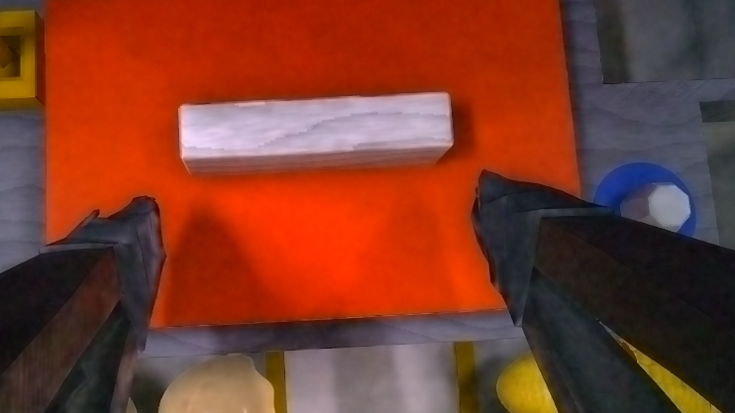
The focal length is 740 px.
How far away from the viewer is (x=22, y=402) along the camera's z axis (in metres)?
0.080

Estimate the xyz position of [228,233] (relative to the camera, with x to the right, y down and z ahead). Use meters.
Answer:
(-0.031, 0.006, 0.162)

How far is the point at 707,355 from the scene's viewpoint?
0.284 ft

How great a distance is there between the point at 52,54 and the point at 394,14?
79 mm

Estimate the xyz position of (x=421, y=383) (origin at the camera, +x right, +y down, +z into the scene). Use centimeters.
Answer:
(2.5, 8.6, 36.3)

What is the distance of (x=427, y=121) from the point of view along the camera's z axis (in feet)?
0.505

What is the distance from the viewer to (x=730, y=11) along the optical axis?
0.294 meters

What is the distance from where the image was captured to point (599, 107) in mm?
197

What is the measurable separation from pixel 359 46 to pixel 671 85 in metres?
0.084

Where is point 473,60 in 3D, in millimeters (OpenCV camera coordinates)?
(24, -34, 176)

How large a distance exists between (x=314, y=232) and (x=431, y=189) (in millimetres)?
28

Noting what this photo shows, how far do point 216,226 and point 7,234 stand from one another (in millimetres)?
55

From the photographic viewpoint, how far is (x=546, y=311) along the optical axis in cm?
13.3

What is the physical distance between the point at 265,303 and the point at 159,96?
53 mm

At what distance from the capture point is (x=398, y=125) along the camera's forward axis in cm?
15.3

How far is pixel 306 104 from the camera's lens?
0.151 m

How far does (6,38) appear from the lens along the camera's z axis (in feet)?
0.568
